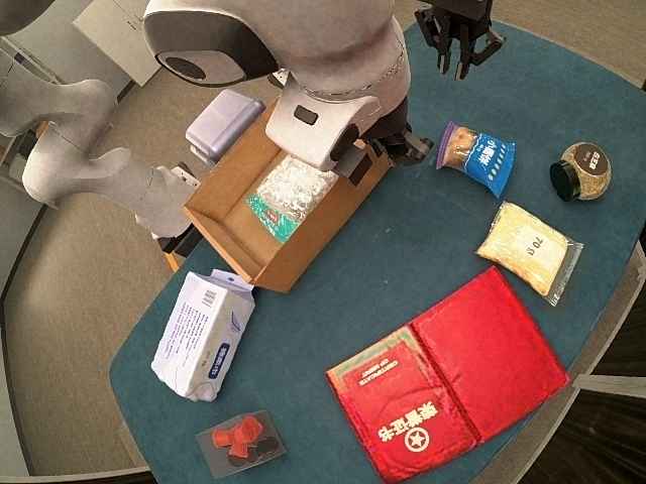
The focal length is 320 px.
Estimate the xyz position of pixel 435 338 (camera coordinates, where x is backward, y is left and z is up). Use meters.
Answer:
(-0.447, -0.167, -0.143)

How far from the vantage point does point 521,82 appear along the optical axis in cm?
54.6

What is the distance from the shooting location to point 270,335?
1.825 feet

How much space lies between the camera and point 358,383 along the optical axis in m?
0.464

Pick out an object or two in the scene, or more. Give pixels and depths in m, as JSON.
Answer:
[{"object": "red certificate folder", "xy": [479, 356], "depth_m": 0.412}, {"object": "round jar", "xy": [586, 159], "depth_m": 0.378}, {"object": "tissue pack", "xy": [202, 341], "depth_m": 0.484}, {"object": "pale yellow bag", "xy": [546, 256], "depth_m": 0.400}, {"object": "blue packet", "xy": [482, 149], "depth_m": 0.473}, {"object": "clear box", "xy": [237, 445], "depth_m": 0.420}]

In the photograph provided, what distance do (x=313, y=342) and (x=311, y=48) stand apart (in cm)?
45.7

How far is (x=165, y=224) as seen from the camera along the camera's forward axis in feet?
2.220

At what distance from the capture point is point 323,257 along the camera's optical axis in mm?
573

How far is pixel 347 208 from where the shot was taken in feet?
1.831

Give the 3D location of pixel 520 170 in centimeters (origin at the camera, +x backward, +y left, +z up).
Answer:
(-48.9, -34.8, 12.5)

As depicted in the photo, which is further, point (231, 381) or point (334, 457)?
point (231, 381)

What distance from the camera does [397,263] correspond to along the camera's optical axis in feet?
1.702

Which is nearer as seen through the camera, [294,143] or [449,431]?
[294,143]

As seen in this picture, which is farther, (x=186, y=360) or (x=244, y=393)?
(x=244, y=393)

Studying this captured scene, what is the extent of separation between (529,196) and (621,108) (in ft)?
1.143

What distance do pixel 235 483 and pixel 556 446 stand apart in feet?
3.055

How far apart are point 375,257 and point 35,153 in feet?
2.092

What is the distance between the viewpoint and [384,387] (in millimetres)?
448
